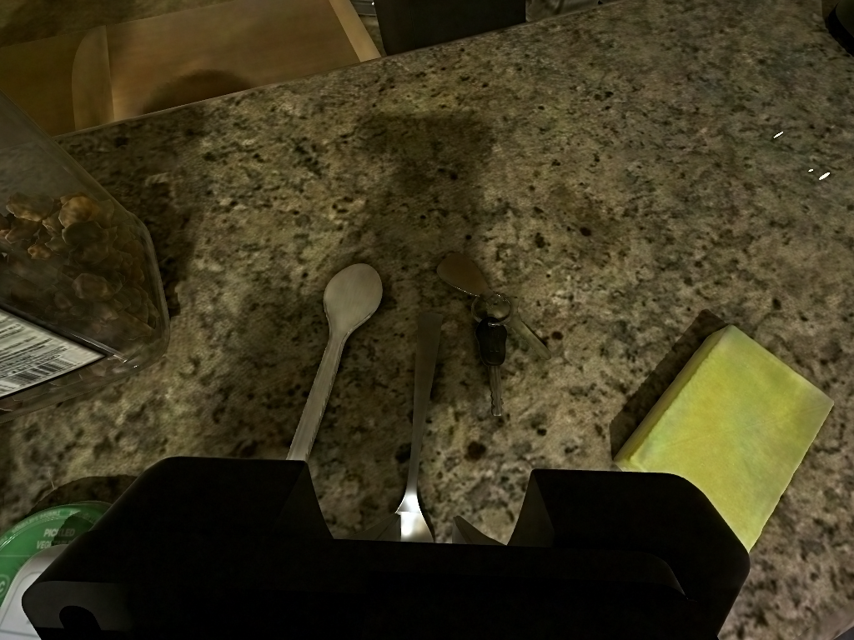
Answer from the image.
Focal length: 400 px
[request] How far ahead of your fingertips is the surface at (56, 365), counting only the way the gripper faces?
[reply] Along where the gripper points, the separation between its tips and the surface at (56, 365) is 2.3 inches.
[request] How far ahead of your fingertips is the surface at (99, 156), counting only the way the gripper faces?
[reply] Along where the gripper points, the separation between its tips and the surface at (99, 156) is 8.4 inches.
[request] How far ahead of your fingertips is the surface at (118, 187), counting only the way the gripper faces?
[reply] Along where the gripper points, the separation between its tips and the surface at (118, 187) is 7.7 inches.
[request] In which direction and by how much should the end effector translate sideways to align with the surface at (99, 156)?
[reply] Measured left/right from the fingertips, the surface at (99, 156) sits 10.1 inches to the left.
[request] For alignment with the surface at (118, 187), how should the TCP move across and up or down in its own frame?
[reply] Pointing the fingers straight at the surface at (118, 187) calls for a shift of 9.2 inches to the left and 4.0 inches up.
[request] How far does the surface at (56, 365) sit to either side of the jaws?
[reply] The left/right gap between the gripper fingers and the surface at (56, 365) measures 7.2 inches to the left.
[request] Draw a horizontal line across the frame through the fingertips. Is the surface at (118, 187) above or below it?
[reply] In the frame, the surface at (118, 187) is above the fingertips.
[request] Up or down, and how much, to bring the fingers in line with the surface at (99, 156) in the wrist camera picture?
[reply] In the wrist view, the vertical jog that puts the tool tip in line with the surface at (99, 156) is 4.9 inches up.
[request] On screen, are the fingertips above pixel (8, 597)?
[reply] Yes.
